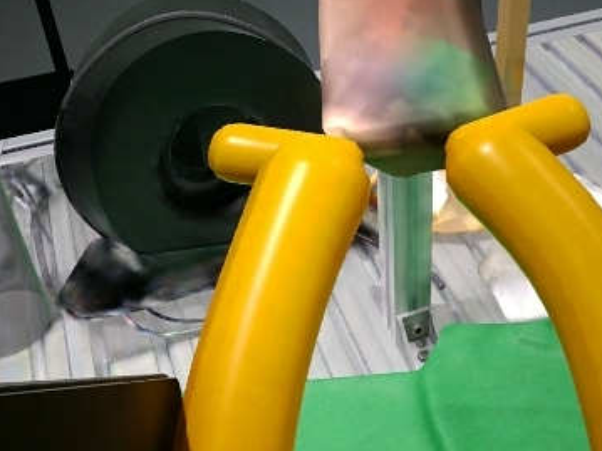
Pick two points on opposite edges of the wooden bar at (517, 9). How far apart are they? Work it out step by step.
Physical size ~ 2.4 cm
Endpoints: (498, 8), (529, 11)
Size in pixels = sqrt((529 - 498)**2 + (11 - 8)**2) = 31 px
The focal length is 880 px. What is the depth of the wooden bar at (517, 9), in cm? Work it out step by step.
Depth = focal length * physical size / size in pixels = 880 * 2.4 / 31 = 68.1 cm
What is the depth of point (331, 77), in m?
0.127
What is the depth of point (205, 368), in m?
0.104
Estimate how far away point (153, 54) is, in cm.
61.4
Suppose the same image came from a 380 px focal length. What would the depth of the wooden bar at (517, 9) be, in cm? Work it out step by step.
Depth = focal length * physical size / size in pixels = 380 * 2.4 / 31 = 29.4 cm
